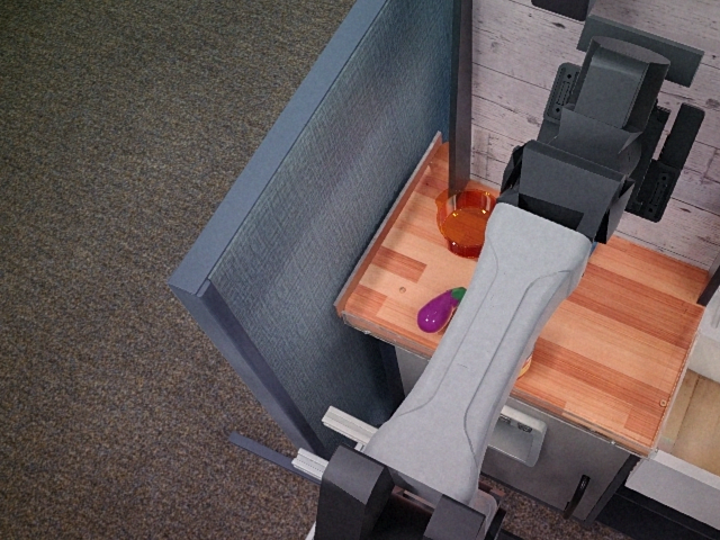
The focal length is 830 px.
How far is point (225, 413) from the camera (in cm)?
150.9
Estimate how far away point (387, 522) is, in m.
0.501
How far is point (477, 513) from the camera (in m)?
0.441
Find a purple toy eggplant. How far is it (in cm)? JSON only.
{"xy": [439, 307], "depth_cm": 97.3}
